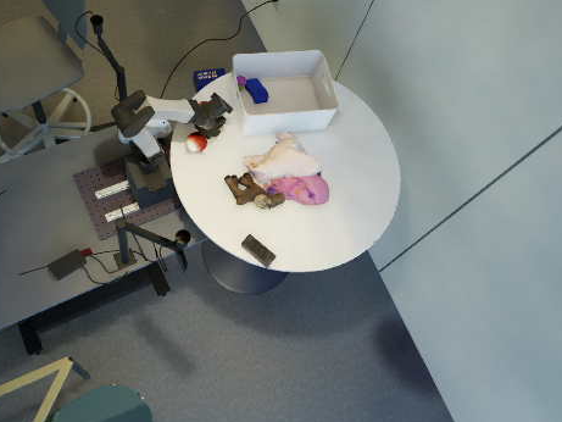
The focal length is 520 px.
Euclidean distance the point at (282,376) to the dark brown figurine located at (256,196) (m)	1.3
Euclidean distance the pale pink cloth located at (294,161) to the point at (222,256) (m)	1.2
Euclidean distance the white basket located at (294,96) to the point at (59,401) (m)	1.8
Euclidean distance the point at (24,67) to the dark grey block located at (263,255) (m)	1.5
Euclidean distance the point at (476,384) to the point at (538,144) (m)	1.3
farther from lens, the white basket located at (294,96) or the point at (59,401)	point at (59,401)
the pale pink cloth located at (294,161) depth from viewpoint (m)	1.9
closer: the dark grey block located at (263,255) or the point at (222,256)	dark grey block located at (263,255)
